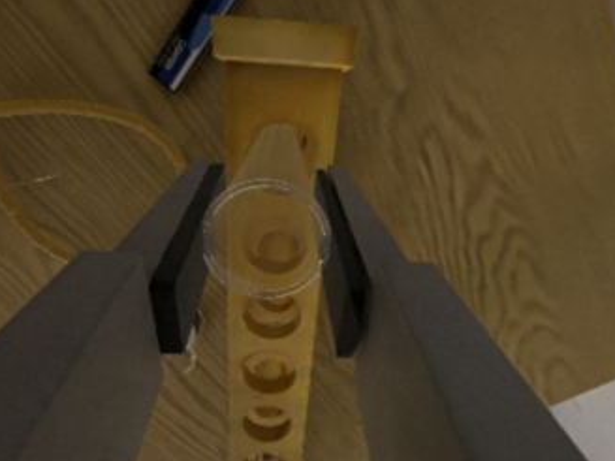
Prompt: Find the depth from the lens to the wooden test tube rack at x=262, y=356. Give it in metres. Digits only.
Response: 0.262

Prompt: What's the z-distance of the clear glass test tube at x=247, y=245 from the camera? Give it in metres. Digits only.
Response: 0.074

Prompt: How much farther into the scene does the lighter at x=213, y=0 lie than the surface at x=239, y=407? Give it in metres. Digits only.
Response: 0.032

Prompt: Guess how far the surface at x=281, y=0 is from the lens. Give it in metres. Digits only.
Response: 0.227

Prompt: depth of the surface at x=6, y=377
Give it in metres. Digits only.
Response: 0.023

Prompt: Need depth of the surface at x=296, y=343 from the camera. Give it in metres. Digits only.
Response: 0.166

